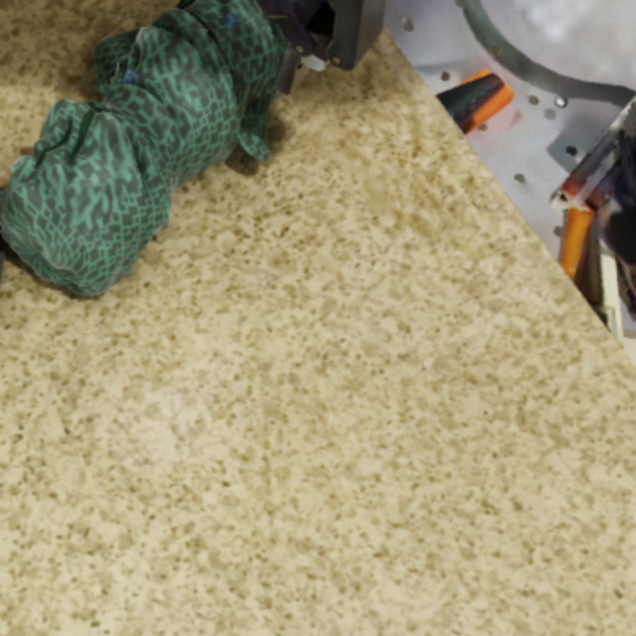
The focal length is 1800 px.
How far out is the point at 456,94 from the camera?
1.058 metres

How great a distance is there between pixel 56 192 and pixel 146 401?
4.14 inches

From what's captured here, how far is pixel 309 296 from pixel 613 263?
226mm

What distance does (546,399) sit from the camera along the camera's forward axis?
865 mm

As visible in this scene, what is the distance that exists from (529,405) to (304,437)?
0.110m

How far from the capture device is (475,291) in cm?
88.5

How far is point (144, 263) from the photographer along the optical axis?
0.864m

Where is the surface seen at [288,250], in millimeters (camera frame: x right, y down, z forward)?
(-14, -33, 879)

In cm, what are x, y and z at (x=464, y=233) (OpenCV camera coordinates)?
(7.3, -4.2, 89.9)

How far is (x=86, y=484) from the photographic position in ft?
2.661

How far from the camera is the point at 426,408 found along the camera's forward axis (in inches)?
33.58

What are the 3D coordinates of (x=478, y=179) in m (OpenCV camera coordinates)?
(0.082, -0.070, 0.914)

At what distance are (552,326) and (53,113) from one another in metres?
0.263

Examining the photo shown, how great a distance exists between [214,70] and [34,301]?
13.8cm

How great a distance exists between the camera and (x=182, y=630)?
789mm

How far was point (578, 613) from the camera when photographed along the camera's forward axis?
820 millimetres

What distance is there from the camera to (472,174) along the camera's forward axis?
0.915 metres
